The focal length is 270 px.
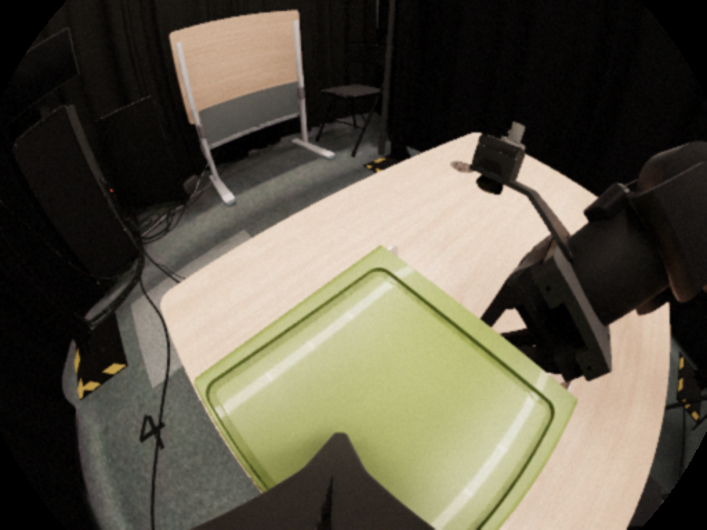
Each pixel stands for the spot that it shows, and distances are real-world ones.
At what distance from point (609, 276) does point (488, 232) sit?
0.28 meters

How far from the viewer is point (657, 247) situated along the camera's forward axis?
0.206 feet

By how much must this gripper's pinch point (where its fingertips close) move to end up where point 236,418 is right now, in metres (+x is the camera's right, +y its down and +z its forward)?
(-0.043, -0.002, 0.009)

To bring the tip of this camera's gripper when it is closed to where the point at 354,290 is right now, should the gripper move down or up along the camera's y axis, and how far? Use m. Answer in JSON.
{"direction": "up", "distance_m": 0.051}

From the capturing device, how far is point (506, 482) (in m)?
0.07

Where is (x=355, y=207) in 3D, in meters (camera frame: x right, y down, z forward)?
(0.003, -0.083, 0.382)

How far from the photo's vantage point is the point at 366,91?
152.7 cm

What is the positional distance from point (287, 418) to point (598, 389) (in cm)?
32.5

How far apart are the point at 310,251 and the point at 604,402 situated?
1.311 ft

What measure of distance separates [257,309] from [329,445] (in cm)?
22.5

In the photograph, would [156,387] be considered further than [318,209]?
Yes

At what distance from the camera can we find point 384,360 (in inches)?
4.24

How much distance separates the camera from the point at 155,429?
62.9cm

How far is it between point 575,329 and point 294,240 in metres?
0.31

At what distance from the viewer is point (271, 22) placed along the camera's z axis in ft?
3.71

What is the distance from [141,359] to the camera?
800 mm

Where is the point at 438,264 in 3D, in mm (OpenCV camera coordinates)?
(101, -1, 310)

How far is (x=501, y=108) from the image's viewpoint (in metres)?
1.19

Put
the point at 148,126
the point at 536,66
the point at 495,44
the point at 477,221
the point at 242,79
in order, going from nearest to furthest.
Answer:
the point at 477,221 < the point at 536,66 < the point at 495,44 < the point at 148,126 < the point at 242,79

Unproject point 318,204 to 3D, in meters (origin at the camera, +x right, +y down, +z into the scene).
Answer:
(-0.052, -0.088, 0.387)

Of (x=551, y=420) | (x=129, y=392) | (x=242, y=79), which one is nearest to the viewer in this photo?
(x=551, y=420)

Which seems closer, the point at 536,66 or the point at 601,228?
the point at 601,228

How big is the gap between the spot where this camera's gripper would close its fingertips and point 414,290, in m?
0.08

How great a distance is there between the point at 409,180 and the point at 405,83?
1.28 meters

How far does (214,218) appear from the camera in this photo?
1.35m

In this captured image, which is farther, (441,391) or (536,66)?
(536,66)

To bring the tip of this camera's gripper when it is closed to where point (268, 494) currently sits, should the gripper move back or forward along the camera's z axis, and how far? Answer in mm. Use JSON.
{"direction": "back", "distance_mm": 46}
